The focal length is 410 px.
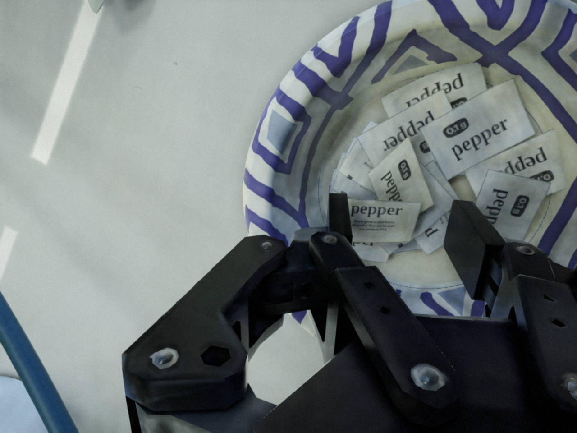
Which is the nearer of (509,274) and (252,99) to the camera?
(509,274)

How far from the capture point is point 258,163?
15.3 centimetres

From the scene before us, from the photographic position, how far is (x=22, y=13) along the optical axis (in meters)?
0.18

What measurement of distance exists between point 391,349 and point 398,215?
0.10m

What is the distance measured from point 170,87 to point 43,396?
0.428 ft

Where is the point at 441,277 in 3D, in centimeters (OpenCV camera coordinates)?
(7.4, 2.9, 19.7)

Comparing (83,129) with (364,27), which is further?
(83,129)

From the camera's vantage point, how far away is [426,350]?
7.6 cm

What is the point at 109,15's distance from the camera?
17.6 cm

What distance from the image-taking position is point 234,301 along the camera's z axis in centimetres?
9.5

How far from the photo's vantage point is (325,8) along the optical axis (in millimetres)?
165

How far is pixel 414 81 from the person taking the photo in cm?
15.8

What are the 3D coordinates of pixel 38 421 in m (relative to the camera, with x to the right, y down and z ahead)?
(-0.151, 0.124, 0.249)

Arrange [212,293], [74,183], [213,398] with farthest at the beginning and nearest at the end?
[74,183] → [212,293] → [213,398]

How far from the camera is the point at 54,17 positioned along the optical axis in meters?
0.18

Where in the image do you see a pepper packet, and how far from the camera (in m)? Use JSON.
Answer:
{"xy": [373, 226], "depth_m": 0.180}

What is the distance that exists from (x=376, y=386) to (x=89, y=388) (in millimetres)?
240

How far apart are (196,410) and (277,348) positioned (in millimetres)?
154
